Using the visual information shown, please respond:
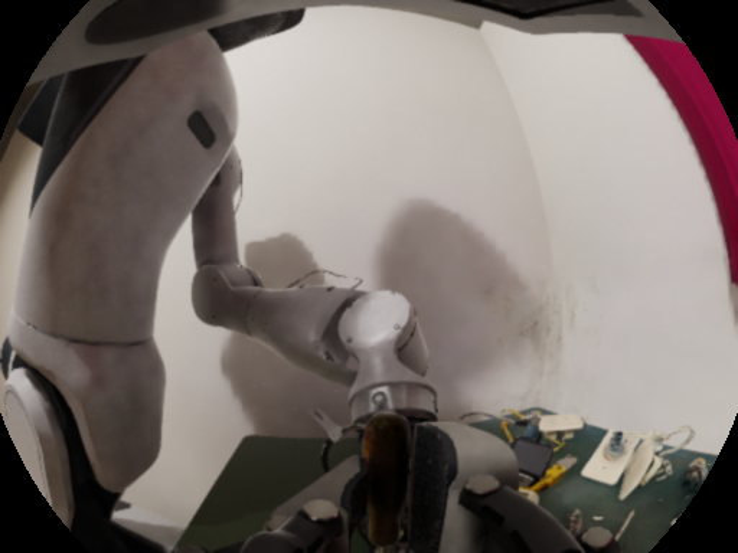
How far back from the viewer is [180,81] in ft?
0.59

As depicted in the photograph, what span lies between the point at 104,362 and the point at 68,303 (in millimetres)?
70

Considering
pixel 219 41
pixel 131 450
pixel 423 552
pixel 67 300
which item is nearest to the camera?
pixel 423 552

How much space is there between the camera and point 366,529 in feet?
0.38

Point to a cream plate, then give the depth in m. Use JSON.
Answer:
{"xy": [607, 467], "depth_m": 0.222}

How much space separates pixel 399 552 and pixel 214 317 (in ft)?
1.28

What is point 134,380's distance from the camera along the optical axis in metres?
0.20

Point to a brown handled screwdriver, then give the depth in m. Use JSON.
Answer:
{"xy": [381, 457], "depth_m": 0.081}

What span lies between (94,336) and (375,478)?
288mm

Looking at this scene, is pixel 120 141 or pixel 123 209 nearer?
pixel 120 141

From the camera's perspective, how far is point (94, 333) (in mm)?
165

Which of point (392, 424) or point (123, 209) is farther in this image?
point (123, 209)

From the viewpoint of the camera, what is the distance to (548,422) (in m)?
0.41

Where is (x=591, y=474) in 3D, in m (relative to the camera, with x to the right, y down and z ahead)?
(0.340, 0.302, 0.231)

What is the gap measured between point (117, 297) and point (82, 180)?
0.12 meters

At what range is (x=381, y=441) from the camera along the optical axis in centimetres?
8.2

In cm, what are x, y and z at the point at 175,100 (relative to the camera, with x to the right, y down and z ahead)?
(-19.9, -18.1, 18.5)

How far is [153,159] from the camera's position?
203 millimetres

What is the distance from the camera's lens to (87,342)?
15.9 centimetres
